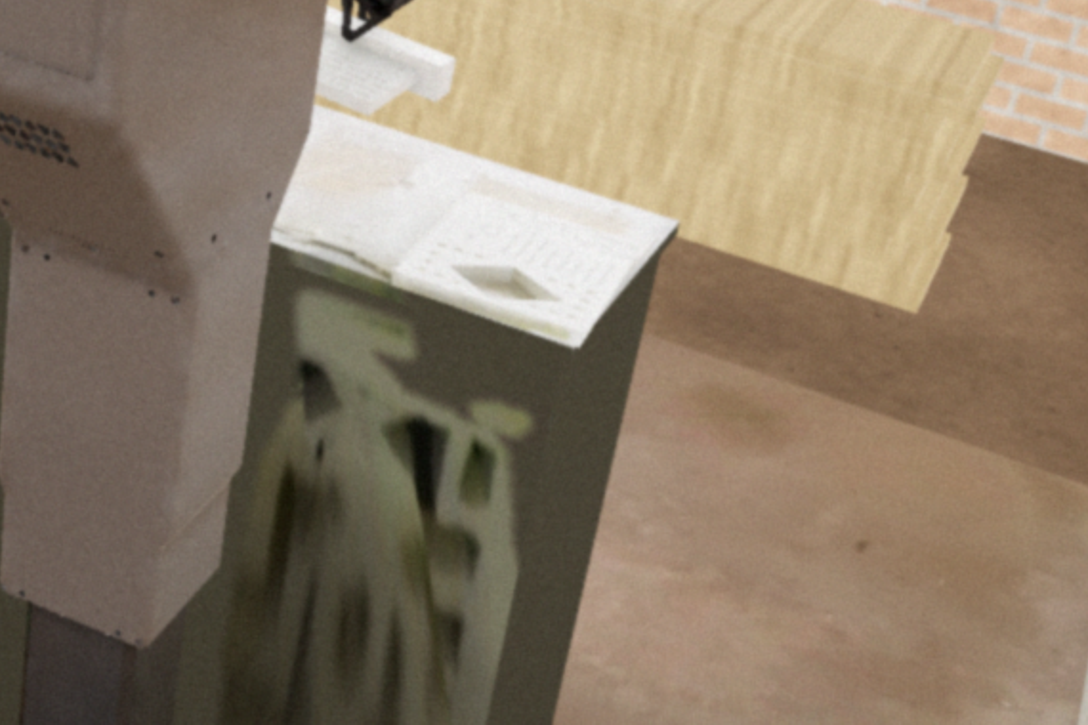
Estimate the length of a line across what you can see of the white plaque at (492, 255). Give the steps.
Physical span ~ 22.6 cm
Opposite edges: (425, 233), (612, 296)
Span in the image = sqrt((612 - 425)**2 + (296 - 233)**2) = 197 px
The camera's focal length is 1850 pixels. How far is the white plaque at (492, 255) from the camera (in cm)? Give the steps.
Depth = focal length * physical span / span in the image = 1850 * 22.6 / 197 = 212.2 cm
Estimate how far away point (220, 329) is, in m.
1.641
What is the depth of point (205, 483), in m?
1.718
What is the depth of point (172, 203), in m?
1.466
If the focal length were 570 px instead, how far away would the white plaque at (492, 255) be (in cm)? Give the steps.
Depth = focal length * physical span / span in the image = 570 * 22.6 / 197 = 65.4 cm
